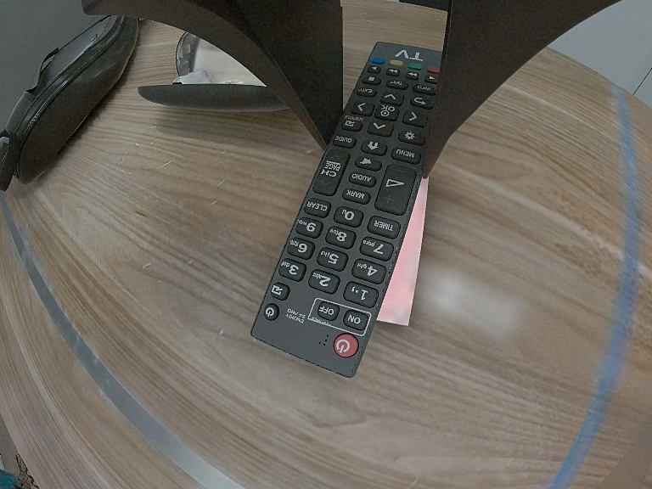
Say the depth of the black backpack at (43, 120). A rough figure will do.
Answer: ~8 inches.
Which has the larger distance to the camera, the black tv remote at (327, 280) or the point at (462, 199)?
Answer: The point at (462, 199).
From the camera's point of view, is the point at (278, 287) or the point at (137, 487) farther away?
Answer: The point at (137, 487).
Camera-to-point at (155, 339) range? A rough figure will do.
Answer: ~7 inches.
The black backpack at (43, 120) from the point at (58, 305), distance? A rough figure will do.
Answer: ~9 inches.
What's the z-distance of the point at (58, 305) from the camera? A rough figure will do.
Answer: ~8 inches.
need distance the point at (155, 339) to the point at (137, 487)
A rough figure will do.
Answer: ~5 inches.
Camera-to-point at (155, 42) range? A rough figure will do.
Answer: ~13 inches.
